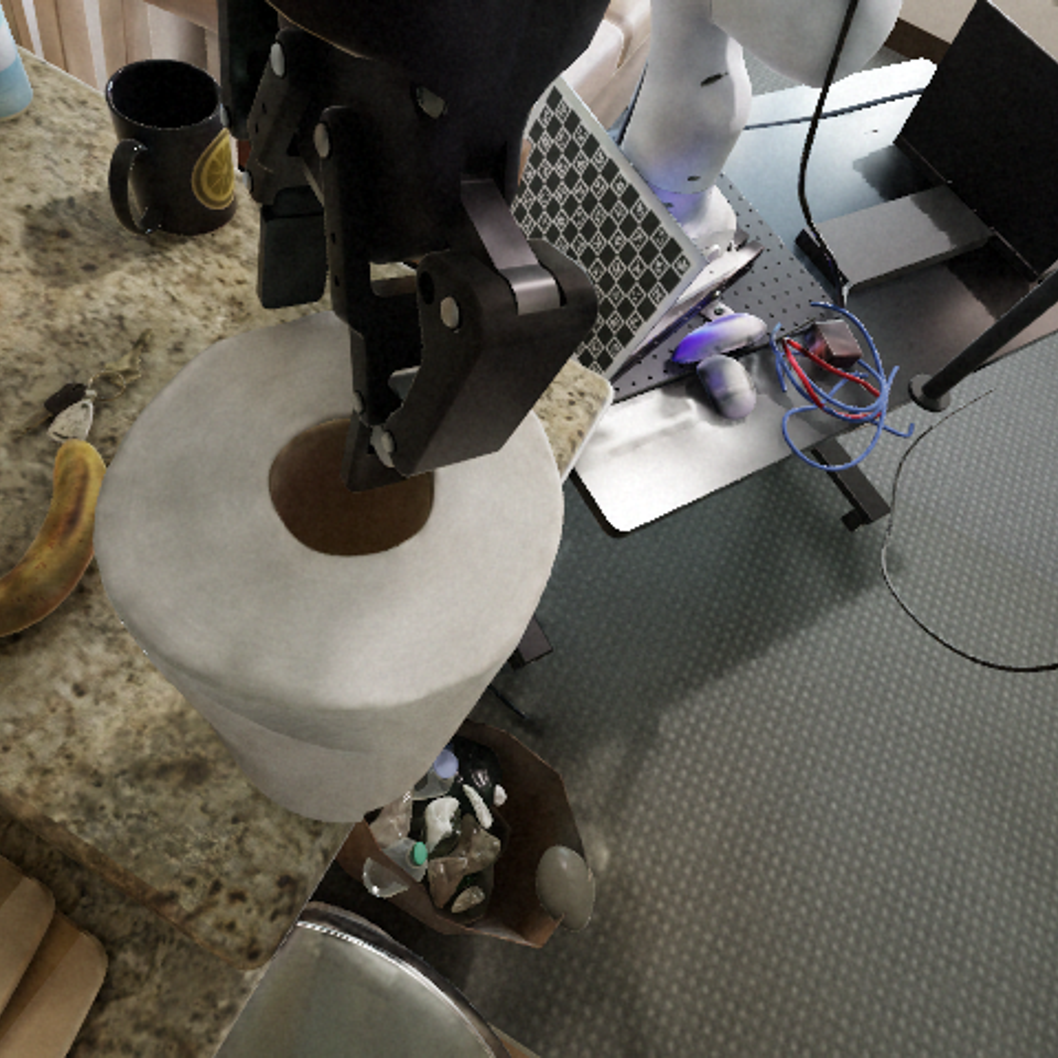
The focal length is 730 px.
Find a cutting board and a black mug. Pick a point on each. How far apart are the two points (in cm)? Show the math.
Cutting board: at (49, 988), depth: about 45.8 cm
Black mug: at (170, 124), depth: about 60.7 cm
Difference in the image plane: about 62.2 cm
Depth difference = 60.7 - 45.8 = 14.9 cm
Distance = sqrt(difference in the image plane^2 + depth difference^2) = sqrt(62.2^2 + 14.9^2) = 64.0 cm
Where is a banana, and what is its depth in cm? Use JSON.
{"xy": [71, 512], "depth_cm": 45.8}
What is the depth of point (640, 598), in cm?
164.8
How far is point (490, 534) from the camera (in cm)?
22.2
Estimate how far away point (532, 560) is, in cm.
22.1
